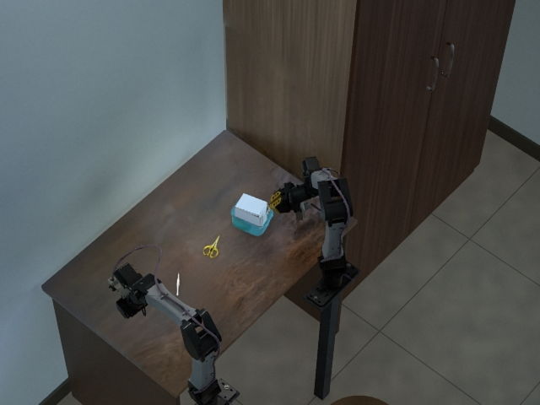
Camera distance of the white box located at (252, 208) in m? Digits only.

4.50

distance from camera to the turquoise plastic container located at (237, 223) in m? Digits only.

4.55

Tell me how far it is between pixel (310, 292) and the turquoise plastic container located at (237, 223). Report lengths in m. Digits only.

0.37

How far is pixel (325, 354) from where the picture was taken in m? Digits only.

4.75

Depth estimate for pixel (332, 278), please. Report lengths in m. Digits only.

4.37

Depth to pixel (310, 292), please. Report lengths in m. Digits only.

4.40

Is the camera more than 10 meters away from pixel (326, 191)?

No

